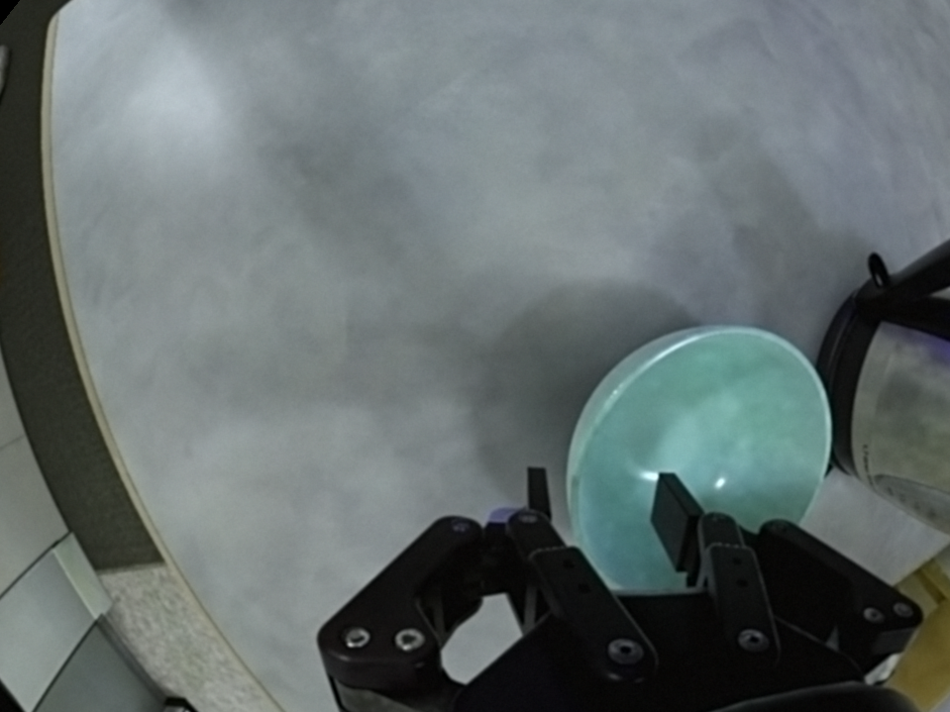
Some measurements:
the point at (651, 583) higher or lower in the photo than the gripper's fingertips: lower
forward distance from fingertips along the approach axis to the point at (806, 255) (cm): 11.1
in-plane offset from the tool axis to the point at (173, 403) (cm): 24.8 to the left, 2.1 up
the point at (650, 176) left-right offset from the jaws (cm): 4.0 to the right
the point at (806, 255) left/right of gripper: right
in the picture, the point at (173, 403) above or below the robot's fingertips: above
